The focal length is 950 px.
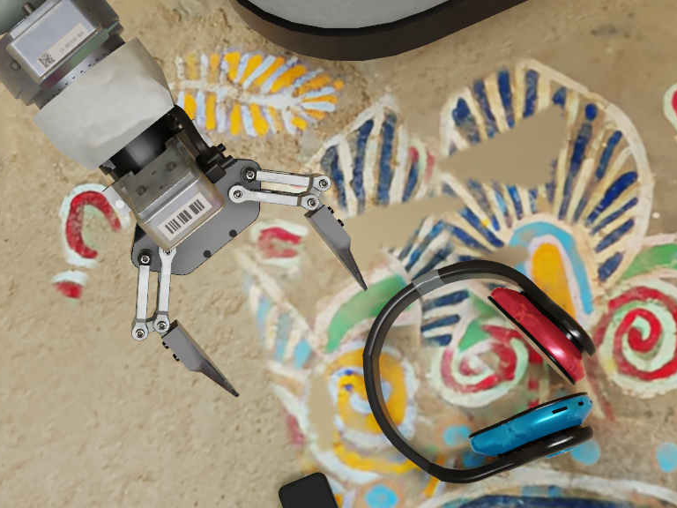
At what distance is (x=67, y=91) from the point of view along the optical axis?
1.667 ft

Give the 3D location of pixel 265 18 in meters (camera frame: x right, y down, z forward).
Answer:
(-0.064, -0.207, 0.841)

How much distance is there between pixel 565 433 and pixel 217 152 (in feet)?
1.215

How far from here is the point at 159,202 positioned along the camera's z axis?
484mm

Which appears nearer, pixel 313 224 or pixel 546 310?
pixel 313 224

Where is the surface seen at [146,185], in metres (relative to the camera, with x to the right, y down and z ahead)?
(-0.101, -0.036, 0.499)

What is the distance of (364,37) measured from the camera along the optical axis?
821 mm

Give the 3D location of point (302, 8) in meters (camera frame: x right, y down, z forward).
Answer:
(-0.030, -0.206, 0.801)

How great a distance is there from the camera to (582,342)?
73.8cm

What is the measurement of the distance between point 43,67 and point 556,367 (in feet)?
1.507

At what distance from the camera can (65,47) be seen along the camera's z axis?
17.87 inches

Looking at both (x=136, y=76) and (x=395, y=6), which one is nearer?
(x=136, y=76)

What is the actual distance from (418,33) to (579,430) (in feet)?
1.182

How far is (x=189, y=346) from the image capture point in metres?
0.566

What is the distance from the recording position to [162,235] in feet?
1.604

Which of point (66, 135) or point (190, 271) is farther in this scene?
point (190, 271)

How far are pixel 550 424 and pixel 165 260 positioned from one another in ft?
1.089

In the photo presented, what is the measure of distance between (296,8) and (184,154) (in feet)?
1.104

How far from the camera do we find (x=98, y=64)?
509 mm

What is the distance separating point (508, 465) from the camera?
0.737 meters

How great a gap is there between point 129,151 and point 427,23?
37.6cm

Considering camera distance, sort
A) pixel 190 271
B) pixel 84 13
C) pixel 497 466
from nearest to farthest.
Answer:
1. pixel 84 13
2. pixel 190 271
3. pixel 497 466

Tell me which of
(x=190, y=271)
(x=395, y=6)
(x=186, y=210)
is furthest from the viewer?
(x=395, y=6)
